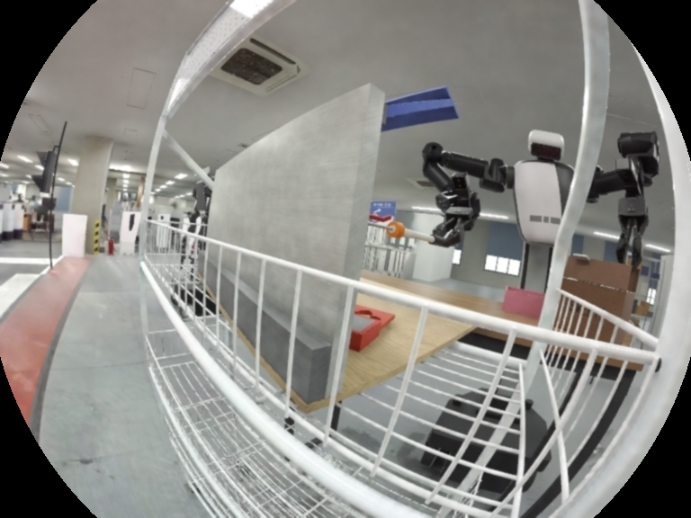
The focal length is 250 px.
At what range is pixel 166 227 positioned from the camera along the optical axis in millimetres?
255

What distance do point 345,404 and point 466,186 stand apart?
1392 millimetres

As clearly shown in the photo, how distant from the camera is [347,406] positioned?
4.465 ft

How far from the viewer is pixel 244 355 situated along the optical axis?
1748 millimetres

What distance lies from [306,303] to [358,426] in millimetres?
1372

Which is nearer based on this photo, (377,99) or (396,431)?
(377,99)

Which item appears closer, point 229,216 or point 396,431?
point 229,216

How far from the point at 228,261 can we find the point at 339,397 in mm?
226

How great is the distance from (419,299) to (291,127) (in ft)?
0.608

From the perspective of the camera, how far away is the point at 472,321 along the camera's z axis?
60 millimetres

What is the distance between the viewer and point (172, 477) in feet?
1.763

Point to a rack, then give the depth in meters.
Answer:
(345, 485), 0.080 meters

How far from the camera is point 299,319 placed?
0.533 feet

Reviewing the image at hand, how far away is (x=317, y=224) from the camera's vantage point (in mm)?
151

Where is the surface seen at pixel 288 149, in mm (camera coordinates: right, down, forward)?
(-47, -91, 188)

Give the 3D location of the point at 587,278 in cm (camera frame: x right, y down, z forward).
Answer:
(51.8, 4.1, 34.9)

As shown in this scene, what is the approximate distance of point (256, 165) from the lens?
0.240 meters

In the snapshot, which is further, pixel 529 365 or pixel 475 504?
pixel 475 504
